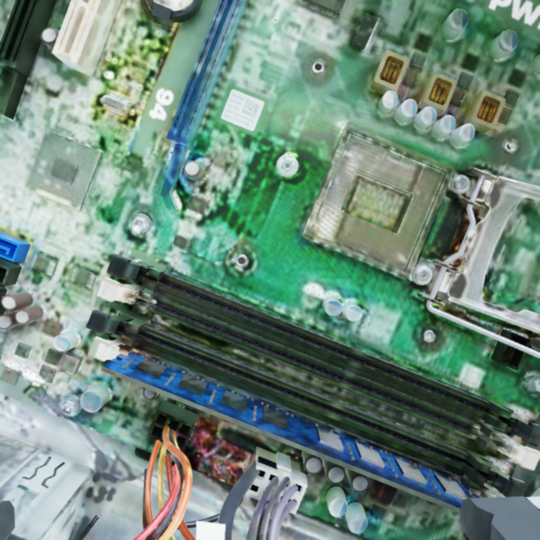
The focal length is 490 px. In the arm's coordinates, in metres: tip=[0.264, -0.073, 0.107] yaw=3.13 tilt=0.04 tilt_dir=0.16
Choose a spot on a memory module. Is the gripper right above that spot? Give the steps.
Memory module: pixel (240, 408)
Going straight down, the gripper lands at: (256, 384)
Gap right in the picture ≈ -0.005 m
Gap up in the picture ≈ -0.003 m
Picture right, in the arm's axes = (cos(yaw), sin(yaw)) = (cos(3.13), sin(3.13)) = (-1.000, 0.012)
Picture up, in the arm's axes = (-sin(yaw), cos(yaw)) = (-0.012, -1.000)
Move = gap right · picture right + gap up · picture up = -0.005 · (-1.000, 0.012) + (-0.003) · (-0.012, -1.000) = (0.005, 0.003) m
Goal = tip + move = (0.264, -0.073) + (0.005, 0.003) = (0.269, -0.070) m
Length of the move = √(0.005² + 0.003²) = 0.006 m
Lined up (within 0.02 m)? 0.006 < 0.02, so yes
